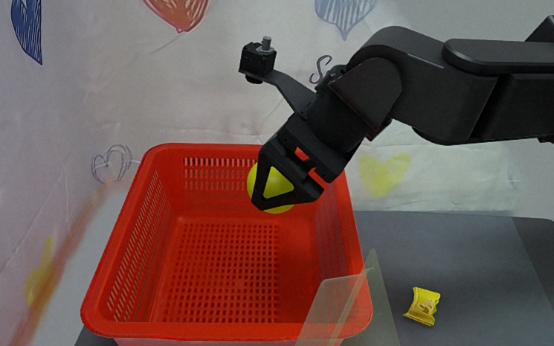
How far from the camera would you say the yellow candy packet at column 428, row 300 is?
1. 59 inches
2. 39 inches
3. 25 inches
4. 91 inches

3.

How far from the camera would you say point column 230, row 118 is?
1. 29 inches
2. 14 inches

1.

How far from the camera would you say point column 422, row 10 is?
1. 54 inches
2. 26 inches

2.

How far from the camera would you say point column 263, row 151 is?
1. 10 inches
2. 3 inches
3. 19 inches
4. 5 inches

3.

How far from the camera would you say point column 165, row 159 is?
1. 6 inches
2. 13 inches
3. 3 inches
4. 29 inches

4.

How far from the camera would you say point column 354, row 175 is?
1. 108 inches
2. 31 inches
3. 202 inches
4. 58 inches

2.

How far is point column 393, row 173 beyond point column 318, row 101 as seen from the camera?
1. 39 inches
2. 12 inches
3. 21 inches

2.

